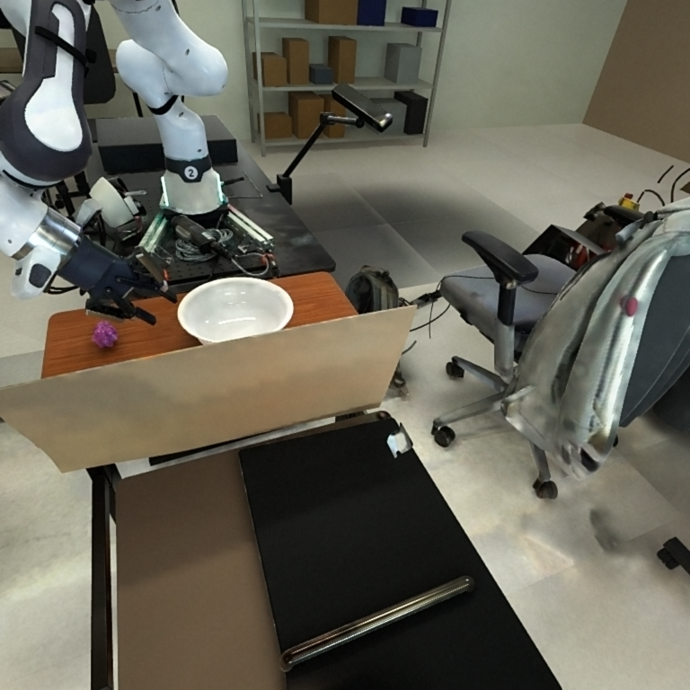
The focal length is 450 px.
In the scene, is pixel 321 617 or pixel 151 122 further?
pixel 151 122

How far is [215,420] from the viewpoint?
0.761 metres

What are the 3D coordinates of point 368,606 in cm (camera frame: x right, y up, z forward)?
(3.3, -36.3, 62.2)

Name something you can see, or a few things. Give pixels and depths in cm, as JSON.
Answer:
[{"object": "brown cardboard sheet", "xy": [224, 380], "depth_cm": 68.6}]

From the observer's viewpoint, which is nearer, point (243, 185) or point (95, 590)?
point (95, 590)

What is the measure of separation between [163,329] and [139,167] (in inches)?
39.98

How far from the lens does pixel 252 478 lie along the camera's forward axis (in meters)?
0.762

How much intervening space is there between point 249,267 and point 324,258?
0.684ft

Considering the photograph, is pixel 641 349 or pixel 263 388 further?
pixel 641 349

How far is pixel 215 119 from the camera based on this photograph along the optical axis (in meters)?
1.854

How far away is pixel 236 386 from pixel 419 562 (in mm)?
386

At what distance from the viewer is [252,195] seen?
1521mm

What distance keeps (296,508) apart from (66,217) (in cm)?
55.6

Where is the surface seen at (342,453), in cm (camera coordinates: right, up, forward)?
(-0.4, -19.6, 81.3)

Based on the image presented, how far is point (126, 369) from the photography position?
59.0 cm

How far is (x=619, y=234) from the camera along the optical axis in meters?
0.934

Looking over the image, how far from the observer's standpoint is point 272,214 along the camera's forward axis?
1.416 m

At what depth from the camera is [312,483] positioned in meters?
0.762
